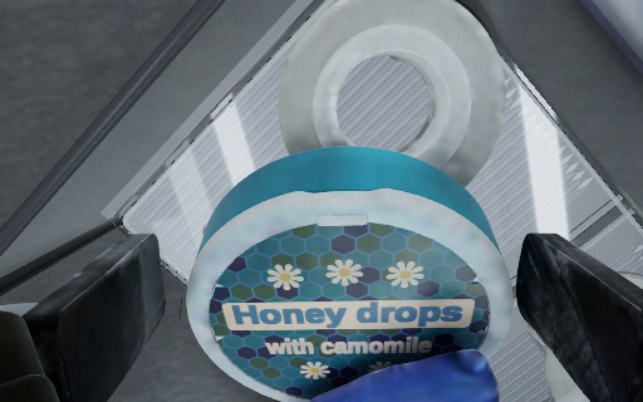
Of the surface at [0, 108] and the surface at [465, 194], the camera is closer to the surface at [465, 194].
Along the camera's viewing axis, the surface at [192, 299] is 99 millimeters out.
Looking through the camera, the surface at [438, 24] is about 96 millimeters away.
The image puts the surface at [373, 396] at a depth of 104 millimeters.
